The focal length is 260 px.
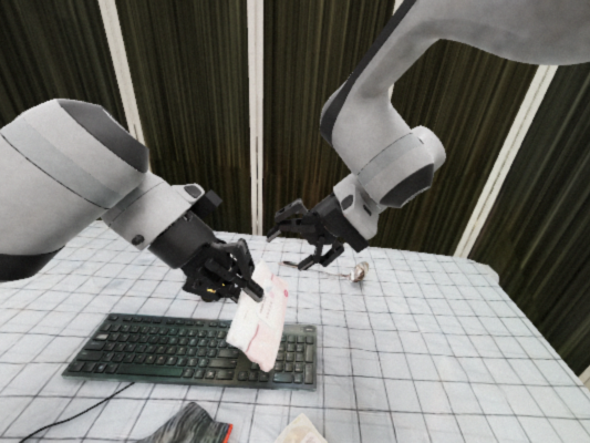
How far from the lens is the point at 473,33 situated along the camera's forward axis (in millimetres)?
176

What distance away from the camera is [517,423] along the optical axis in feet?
1.357

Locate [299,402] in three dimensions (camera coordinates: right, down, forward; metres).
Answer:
(0.012, 0.314, 0.445)

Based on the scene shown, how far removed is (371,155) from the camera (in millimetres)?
313

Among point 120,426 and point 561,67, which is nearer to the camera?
point 120,426

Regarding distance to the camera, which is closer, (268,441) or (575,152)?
(268,441)

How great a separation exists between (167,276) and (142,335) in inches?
7.85

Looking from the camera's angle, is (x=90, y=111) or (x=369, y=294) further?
(x=369, y=294)

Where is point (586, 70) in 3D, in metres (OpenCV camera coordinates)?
(0.786, -0.407, 0.617)

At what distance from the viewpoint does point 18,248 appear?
0.228 m

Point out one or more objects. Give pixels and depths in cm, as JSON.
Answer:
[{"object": "silver ladle", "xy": [359, 272], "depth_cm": 73.7}, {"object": "black keyboard", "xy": [115, 341], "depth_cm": 52.4}]

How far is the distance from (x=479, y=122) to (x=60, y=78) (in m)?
1.486

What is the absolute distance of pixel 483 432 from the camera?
403mm

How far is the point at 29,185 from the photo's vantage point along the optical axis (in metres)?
0.218

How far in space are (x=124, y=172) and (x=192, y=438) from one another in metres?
0.393

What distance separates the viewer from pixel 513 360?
0.516m

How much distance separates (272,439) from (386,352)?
0.270 meters

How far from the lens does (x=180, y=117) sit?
1.105 metres
